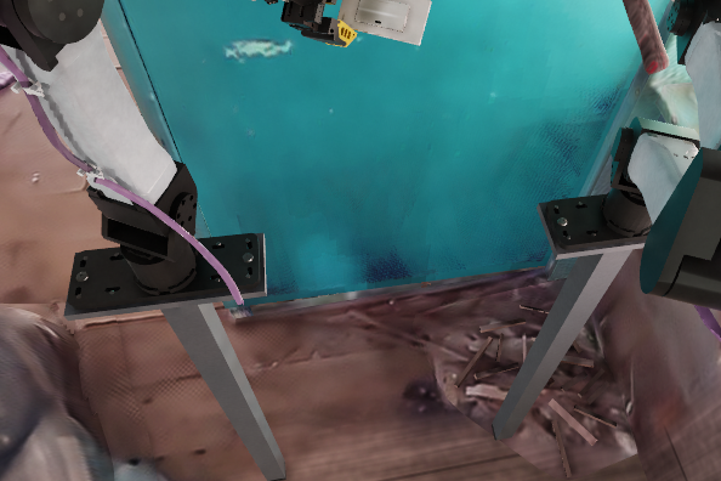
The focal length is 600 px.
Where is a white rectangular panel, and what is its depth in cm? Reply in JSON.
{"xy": [386, 17], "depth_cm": 78.0}
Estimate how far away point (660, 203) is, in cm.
54.9
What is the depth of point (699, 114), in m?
0.51
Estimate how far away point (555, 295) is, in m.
1.79
